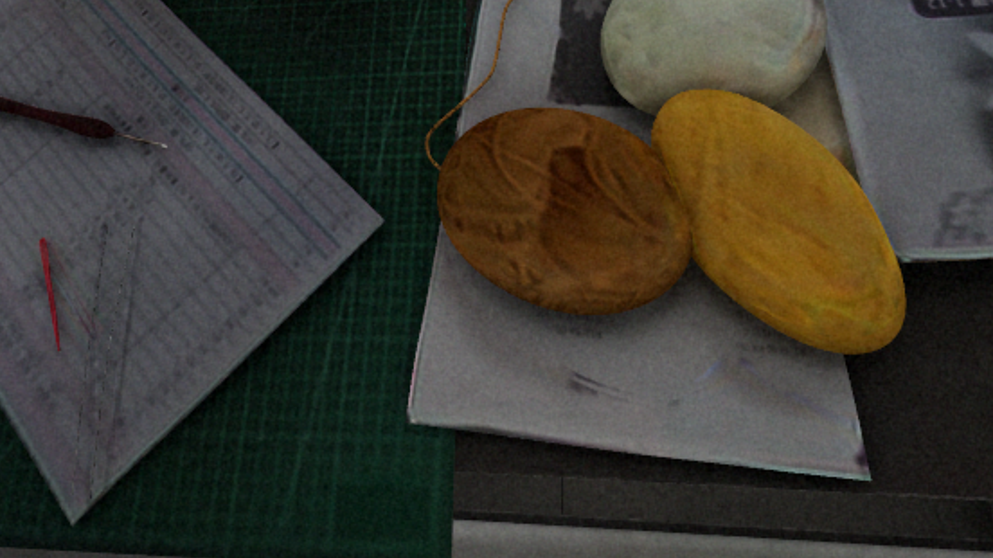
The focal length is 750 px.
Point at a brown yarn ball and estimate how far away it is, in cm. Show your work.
Pixel: (590, 229)
Edges: (439, 211), (683, 211)
Apparent size = 683 - 439 = 244 px
True size ~ 11.1 cm
Distance = focal length * true size / apparent size = 750 * 11.1 / 244 = 34.1 cm
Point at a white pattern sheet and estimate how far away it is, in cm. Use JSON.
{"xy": [227, 236], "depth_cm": 40.4}
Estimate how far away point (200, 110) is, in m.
0.434
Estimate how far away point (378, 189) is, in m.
0.406
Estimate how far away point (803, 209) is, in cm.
31.8
